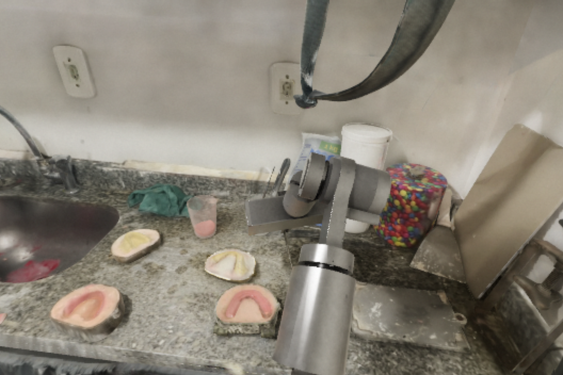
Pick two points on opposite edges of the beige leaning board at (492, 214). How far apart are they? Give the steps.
Actual span ≈ 30.5 cm
Opposite edges: (459, 254), (555, 142)
Span in pixels = √((555 − 459)² + (254 − 142)²) = 148 px
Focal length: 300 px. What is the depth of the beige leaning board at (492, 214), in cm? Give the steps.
Distance = focal length × actual span / span in pixels = 300 × 30.5 / 148 = 61.8 cm
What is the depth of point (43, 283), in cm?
62.1
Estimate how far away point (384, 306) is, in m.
0.600
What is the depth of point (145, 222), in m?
0.812
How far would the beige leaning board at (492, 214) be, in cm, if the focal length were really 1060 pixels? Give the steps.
Distance = focal length × actual span / span in pixels = 1060 × 30.5 / 148 = 218.4 cm
